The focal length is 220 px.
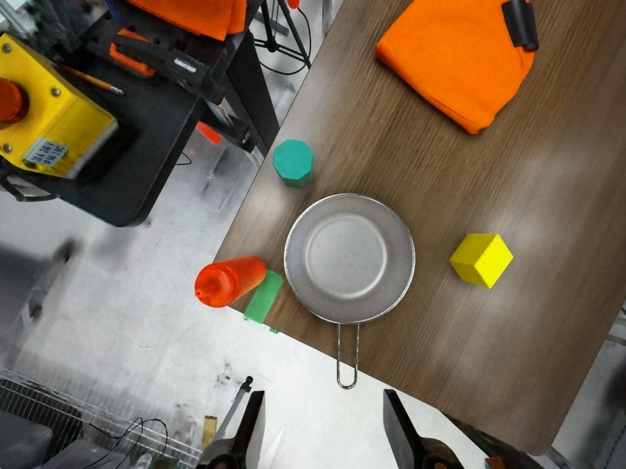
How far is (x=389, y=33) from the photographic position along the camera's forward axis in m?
0.228

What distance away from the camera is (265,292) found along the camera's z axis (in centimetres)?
25.1

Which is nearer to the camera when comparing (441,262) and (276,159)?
(276,159)

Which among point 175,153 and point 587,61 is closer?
point 175,153

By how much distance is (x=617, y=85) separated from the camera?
254mm

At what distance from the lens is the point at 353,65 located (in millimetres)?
250

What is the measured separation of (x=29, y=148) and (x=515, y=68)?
450 mm

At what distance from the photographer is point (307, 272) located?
0.248 m

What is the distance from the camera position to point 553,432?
258mm

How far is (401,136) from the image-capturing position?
251 mm

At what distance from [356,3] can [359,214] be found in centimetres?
23.9

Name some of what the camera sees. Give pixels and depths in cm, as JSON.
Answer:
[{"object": "orange folded cloth", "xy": [441, 36], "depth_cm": 23.1}, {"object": "orange squeeze bottle", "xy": [227, 276], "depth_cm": 15.8}, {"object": "yellow emergency stop box", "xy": [55, 119], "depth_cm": 16.7}, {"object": "green octagonal block", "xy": [295, 168], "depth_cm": 20.9}, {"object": "black clamp", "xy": [141, 50], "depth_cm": 18.1}, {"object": "yellow block", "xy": [475, 265], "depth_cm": 21.4}]

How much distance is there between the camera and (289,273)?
0.228m

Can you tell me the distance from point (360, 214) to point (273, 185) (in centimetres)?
10.4

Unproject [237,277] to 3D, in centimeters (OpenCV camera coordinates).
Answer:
(-5.7, 3.2, 16.5)

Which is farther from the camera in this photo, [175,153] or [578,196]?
[578,196]

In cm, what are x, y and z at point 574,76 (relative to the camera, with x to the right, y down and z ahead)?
(30.2, -18.3, 25.4)

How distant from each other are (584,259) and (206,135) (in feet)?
1.780
